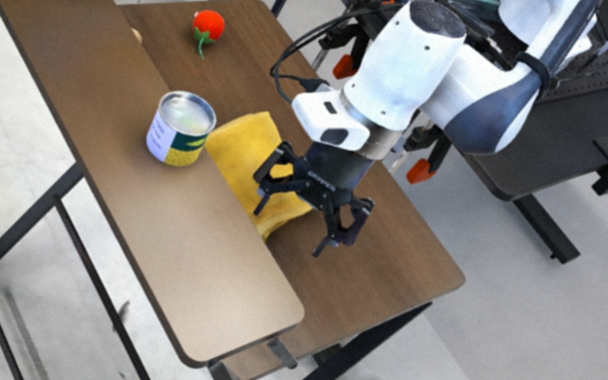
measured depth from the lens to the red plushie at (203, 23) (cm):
118
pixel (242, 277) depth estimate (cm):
79
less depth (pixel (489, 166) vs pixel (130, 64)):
pixel (130, 64)
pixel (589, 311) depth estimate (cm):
235
